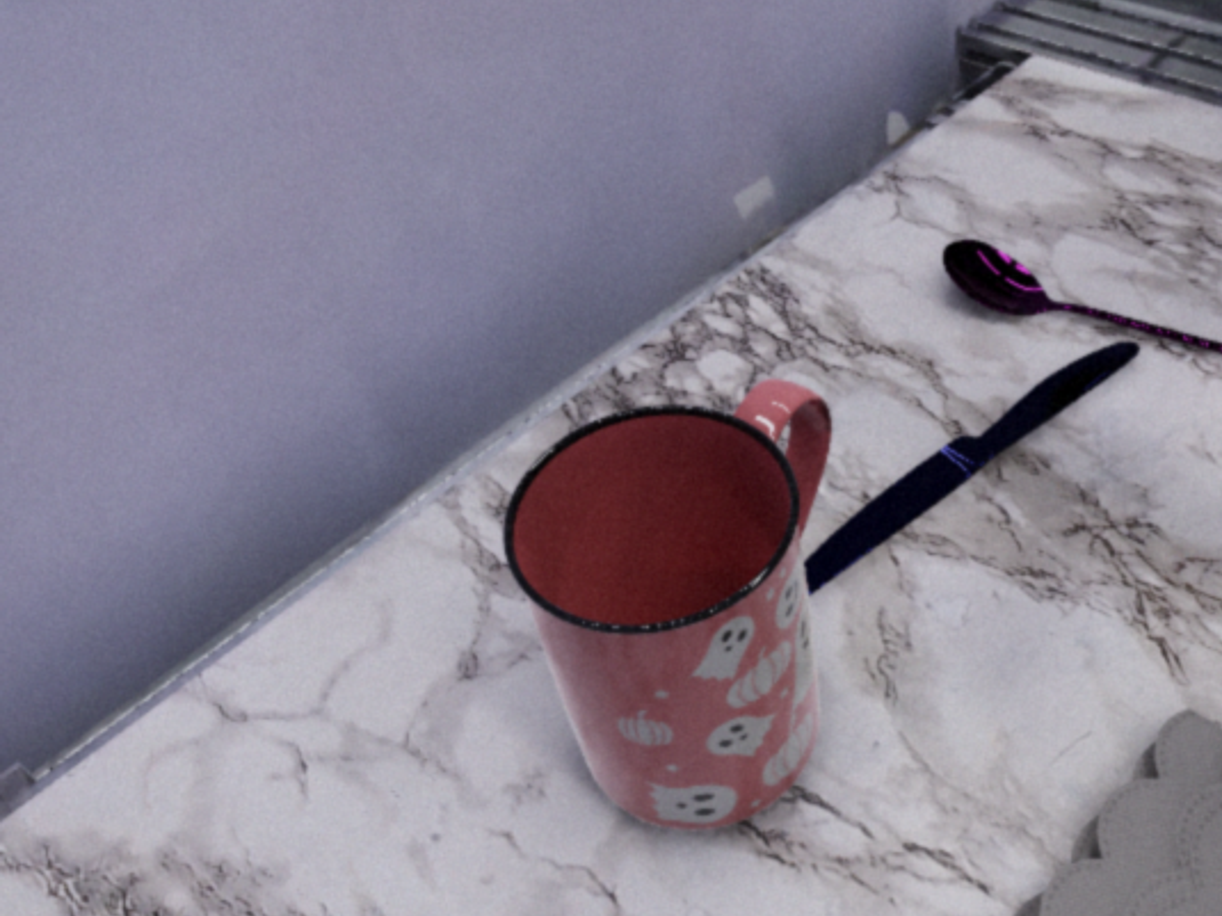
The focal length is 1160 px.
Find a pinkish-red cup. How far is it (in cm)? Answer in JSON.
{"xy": [697, 631], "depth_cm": 31.8}
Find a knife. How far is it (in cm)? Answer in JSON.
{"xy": [894, 515], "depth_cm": 48.3}
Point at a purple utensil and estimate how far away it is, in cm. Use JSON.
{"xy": [992, 284], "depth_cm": 57.9}
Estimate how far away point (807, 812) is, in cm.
39.7
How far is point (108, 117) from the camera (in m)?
0.408
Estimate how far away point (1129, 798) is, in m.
0.373
